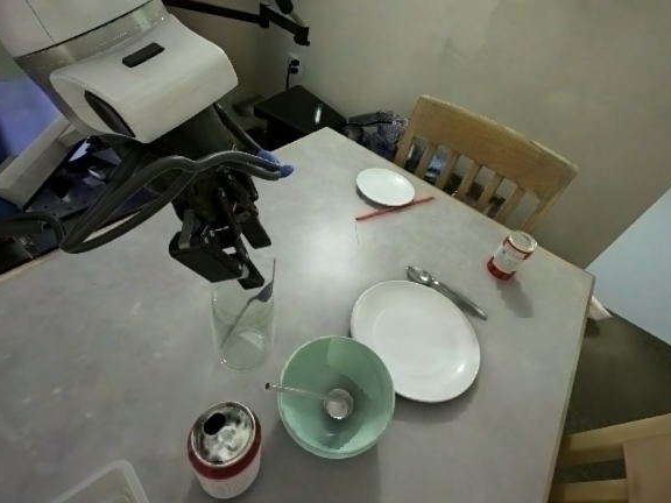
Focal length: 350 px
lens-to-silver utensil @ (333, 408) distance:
45.9 cm
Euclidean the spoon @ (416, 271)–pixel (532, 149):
45.1 cm
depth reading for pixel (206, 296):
54.9 cm
